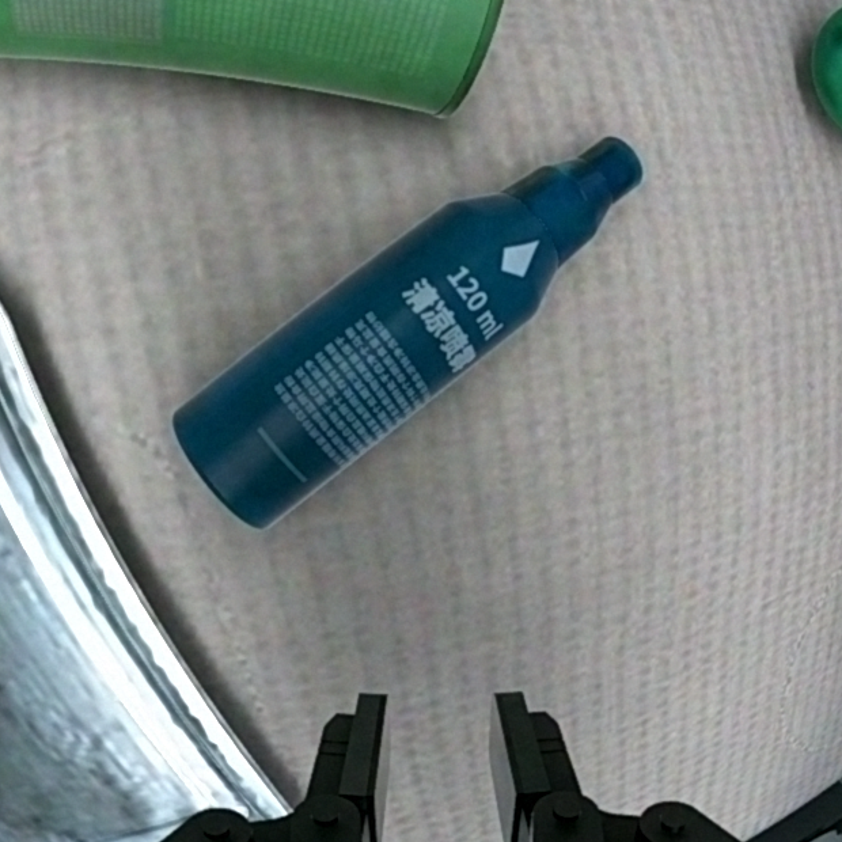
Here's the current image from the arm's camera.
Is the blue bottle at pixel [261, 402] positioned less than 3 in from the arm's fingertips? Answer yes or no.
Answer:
no
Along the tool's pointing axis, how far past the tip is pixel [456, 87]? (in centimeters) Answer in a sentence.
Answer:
Only counting the approach direction, pixel [456, 87] is forward of the fingertip plane by 3.8 cm.
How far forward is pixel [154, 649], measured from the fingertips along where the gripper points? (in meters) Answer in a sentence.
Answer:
Counting only the direction the gripper points, pixel [154, 649] is ahead of the jaw tips by 0.045 m.
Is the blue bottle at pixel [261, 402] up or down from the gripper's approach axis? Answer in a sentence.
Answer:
To aim directly at the blue bottle at pixel [261, 402], the end effector must shift, in its own frame, up.
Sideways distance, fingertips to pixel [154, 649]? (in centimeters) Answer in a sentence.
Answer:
The side offset from the fingertips to pixel [154, 649] works out to 8.8 cm to the left.
